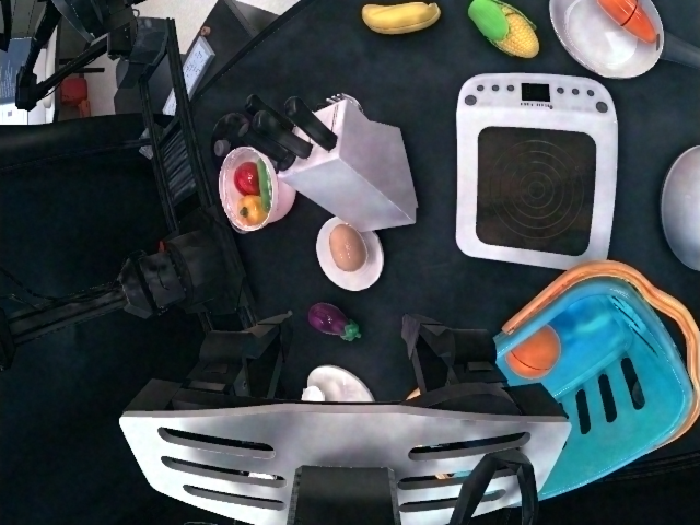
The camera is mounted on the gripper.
Seen from the camera, of the point at (224, 96) and the yellow banana @ (392, 22) the further one is the point at (224, 96).
From the viewpoint, the point at (359, 375) is farther than the egg @ (348, 242) by approximately 10.7 centimeters.
The camera is separated from the green toy @ (492, 28) by 21.8 centimeters.
As for the purple eggplant @ (339, 325) and the white toy induction cooker @ (557, 206), the farther away is the purple eggplant.
In this image, the depth of the grey block @ (357, 195) is roughly 29.4 centimeters.
The distance between the lens and the point at (585, 486) is 30.2 centimeters.
From where the picture was taken, the point at (611, 203) is about 21.7 centimeters away.
